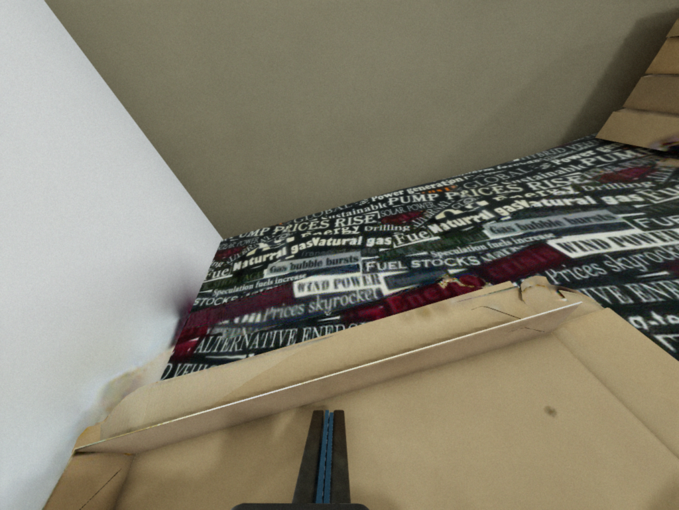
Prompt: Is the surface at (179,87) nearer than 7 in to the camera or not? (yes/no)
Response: no

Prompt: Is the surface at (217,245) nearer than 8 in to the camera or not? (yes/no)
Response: no

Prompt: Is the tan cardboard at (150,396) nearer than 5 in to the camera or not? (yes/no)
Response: no

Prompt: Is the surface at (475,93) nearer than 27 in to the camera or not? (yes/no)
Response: yes

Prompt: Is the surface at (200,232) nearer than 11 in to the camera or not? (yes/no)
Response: no

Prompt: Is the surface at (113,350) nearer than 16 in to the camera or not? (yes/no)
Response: yes

